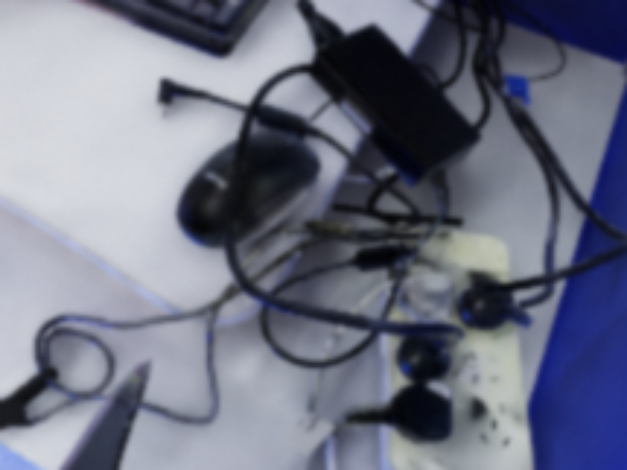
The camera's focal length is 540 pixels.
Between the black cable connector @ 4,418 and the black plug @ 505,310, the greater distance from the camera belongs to the black plug.
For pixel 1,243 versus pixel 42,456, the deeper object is pixel 1,243.
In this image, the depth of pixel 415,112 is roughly 42.3 centimetres.
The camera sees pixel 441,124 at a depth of 42.4 centimetres.
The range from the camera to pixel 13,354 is 34.8 centimetres.
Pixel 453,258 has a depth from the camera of 41.3 centimetres.
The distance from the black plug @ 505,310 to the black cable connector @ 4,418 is 33.6 centimetres.
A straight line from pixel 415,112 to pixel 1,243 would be 32.7 centimetres long.
